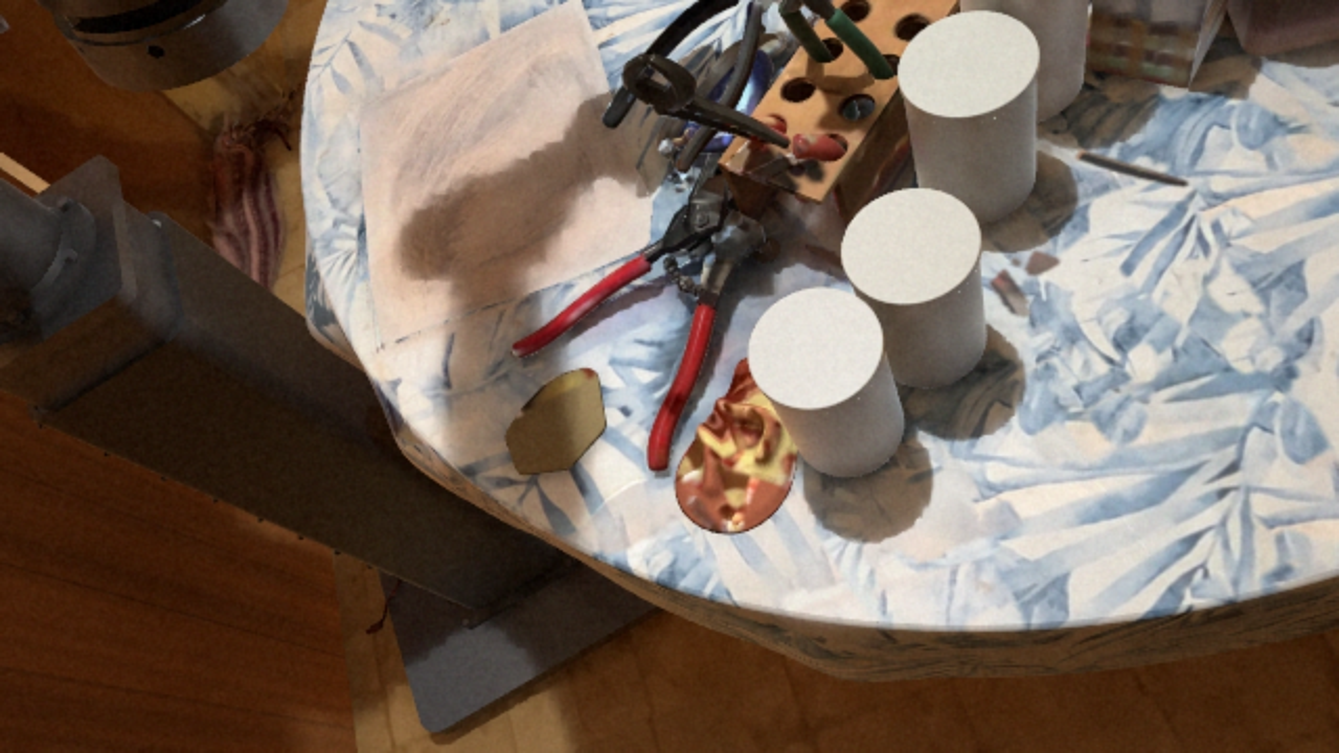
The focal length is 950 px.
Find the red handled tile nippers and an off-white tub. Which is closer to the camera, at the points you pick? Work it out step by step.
Red handled tile nippers: pixel (712, 208), depth ~ 66.3 cm
Off-white tub: pixel (948, 74), depth ~ 55.3 cm
Depths: 55.3 < 66.3
Closer: off-white tub
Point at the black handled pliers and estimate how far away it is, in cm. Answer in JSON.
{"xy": [747, 55], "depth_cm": 67.5}
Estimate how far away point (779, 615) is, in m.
0.568
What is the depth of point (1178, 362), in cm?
55.3
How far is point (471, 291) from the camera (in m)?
0.750
